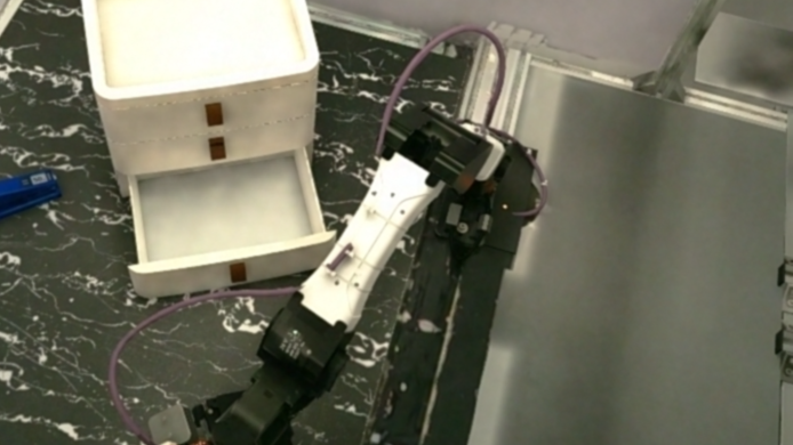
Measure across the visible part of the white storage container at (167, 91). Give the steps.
Actual size ≈ 26.5 cm
Opposite edges: (105, 131), (315, 103)
Size in pixels = √((315 - 105)² + (131 - 103)²) = 212 px
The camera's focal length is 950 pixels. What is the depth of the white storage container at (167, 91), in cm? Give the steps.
Distance = focal length × actual size / size in pixels = 950 × 26.5 / 212 = 118.8 cm
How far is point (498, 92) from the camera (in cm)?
98.5
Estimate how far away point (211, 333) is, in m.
1.234
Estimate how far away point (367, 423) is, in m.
1.192
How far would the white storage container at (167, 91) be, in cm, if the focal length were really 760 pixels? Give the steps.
Distance = focal length × actual size / size in pixels = 760 × 26.5 / 212 = 95.0 cm
